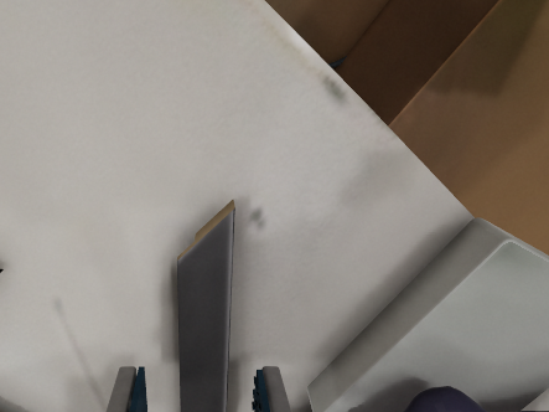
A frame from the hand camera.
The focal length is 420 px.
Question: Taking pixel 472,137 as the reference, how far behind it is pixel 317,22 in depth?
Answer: 336 mm

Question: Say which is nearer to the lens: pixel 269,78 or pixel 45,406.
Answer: pixel 269,78

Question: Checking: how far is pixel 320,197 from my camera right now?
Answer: 151 mm

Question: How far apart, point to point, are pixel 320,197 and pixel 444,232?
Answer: 48 mm

